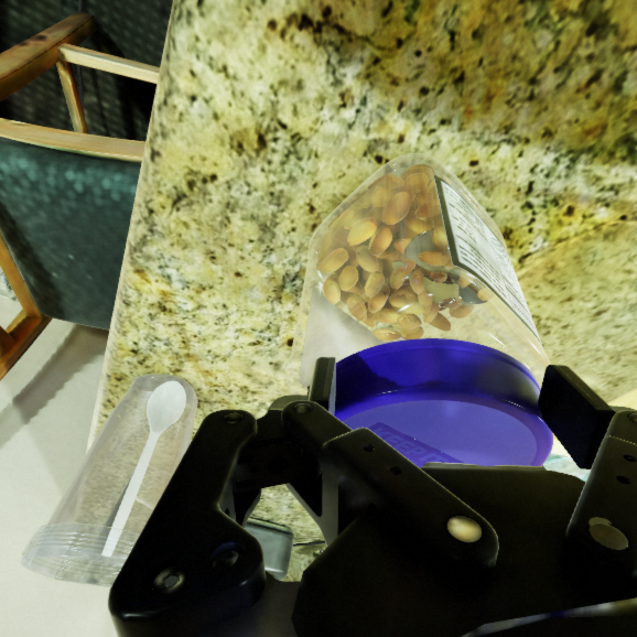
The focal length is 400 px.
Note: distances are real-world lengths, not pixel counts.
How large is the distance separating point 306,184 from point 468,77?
113mm

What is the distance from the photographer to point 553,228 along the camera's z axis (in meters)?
0.279

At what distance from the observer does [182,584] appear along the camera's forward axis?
6.4 centimetres

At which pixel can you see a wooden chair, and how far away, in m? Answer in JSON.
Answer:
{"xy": [65, 197], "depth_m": 0.702}

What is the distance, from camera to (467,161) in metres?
0.255

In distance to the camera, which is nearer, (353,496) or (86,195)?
(353,496)

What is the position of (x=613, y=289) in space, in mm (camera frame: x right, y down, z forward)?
(239, -23, 309)

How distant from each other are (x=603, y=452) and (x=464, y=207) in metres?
0.169

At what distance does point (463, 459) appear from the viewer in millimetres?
175

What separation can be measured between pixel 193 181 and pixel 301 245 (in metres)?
0.084

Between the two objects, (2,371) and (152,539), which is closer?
(152,539)

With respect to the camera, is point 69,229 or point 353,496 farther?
point 69,229

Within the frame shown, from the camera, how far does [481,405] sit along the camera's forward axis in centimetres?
14.4

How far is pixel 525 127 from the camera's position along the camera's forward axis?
237 mm

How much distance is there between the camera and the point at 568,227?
277 mm

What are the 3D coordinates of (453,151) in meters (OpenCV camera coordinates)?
(0.085, -0.103, 0.252)

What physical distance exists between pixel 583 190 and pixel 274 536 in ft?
2.486

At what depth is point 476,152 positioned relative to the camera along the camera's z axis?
25.1cm
